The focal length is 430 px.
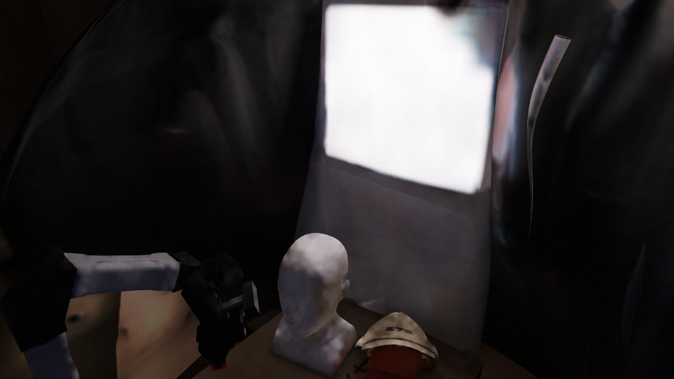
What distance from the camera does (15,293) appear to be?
2.138ft

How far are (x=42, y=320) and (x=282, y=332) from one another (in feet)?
1.87

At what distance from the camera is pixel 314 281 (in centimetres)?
92.5

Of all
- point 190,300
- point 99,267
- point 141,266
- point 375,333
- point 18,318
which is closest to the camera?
point 18,318

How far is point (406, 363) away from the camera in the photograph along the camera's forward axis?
94.2 centimetres

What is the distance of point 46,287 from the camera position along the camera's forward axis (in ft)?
2.03

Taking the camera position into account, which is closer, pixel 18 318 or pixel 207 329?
pixel 18 318

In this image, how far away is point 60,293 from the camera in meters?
0.63

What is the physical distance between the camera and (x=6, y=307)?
639 mm

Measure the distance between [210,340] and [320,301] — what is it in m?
0.24

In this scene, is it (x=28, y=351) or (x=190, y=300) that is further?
(x=190, y=300)

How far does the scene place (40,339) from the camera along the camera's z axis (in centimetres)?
63.2

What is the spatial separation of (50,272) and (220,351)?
40.4cm

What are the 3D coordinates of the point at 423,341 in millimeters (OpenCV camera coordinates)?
(204, 359, 1002)

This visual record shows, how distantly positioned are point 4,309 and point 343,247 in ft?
2.09

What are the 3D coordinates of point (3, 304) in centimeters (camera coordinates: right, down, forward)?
(-50.7, 17.6, 64.8)

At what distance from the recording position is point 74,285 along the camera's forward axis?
65.7 centimetres

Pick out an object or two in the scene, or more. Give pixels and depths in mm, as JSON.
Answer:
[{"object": "beige baseball cap", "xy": [392, 328], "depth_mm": 1022}]
